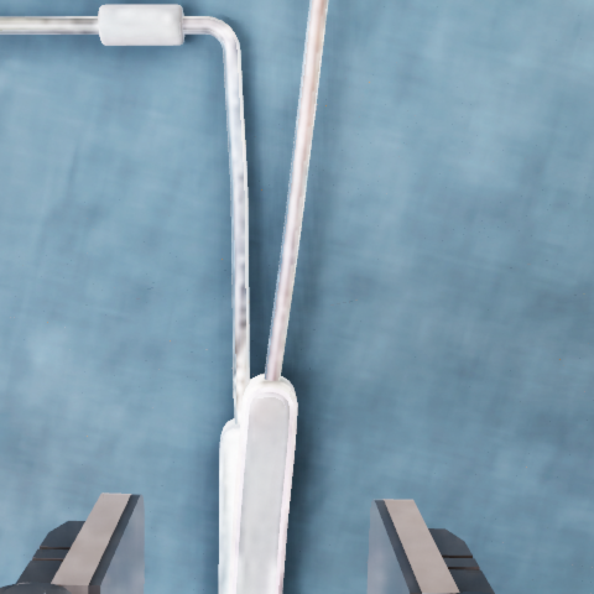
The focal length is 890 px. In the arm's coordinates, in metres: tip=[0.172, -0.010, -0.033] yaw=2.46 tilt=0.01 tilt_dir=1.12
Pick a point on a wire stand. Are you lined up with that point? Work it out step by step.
Wire stand: pixel (264, 491)
Spot straight below the gripper: (258, 452)
Gap right in the picture ≈ 0.002 m
Gap up in the picture ≈ -0.010 m
Picture right, in the arm's axes = (cos(yaw), sin(yaw)) = (cos(2.46), sin(2.46)) = (-0.777, 0.630)
Picture up, in the arm's axes = (-sin(yaw), cos(yaw)) = (-0.630, -0.777)
Move = gap right × picture right + gap up × picture up = 0.002 × (-0.777, 0.630) + (-0.010) × (-0.630, -0.777) = (0.005, 0.009) m
Goal = tip + move = (0.172, -0.010) + (0.005, 0.009) = (0.177, -0.001) m
Length of the move = √(0.005² + 0.009²) = 0.010 m
Lined up (within 0.02 m)? 0.010 < 0.02, so yes
